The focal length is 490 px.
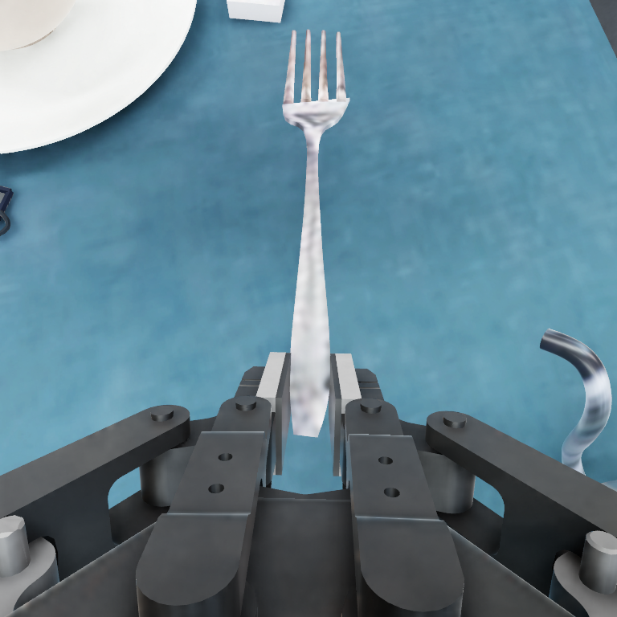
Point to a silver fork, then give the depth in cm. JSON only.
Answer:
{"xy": [308, 359], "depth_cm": 15.6}

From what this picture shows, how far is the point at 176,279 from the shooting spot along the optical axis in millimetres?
236

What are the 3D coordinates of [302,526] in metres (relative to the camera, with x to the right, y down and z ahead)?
(-0.001, 0.034, 0.077)

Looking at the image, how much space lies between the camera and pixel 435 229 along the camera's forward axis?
9.55 inches

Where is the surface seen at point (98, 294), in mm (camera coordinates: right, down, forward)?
(-101, -7, 234)

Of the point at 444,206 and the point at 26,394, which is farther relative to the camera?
the point at 444,206

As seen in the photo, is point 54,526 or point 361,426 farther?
point 361,426

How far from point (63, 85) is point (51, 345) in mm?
145

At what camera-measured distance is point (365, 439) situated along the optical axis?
9.1 centimetres

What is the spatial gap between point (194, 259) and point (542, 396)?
6.83 inches

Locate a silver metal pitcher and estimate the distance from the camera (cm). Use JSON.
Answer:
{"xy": [593, 376], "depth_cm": 14.0}

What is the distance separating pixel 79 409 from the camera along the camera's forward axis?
0.716 feet

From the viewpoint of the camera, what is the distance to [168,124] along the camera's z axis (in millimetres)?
263

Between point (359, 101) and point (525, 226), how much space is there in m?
0.11

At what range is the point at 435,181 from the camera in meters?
0.25

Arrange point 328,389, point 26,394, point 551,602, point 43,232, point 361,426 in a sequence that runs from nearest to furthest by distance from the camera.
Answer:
point 551,602, point 361,426, point 328,389, point 26,394, point 43,232

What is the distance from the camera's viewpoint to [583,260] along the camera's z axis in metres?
0.24

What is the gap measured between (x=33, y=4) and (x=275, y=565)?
27.2 centimetres

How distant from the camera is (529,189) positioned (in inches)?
9.79
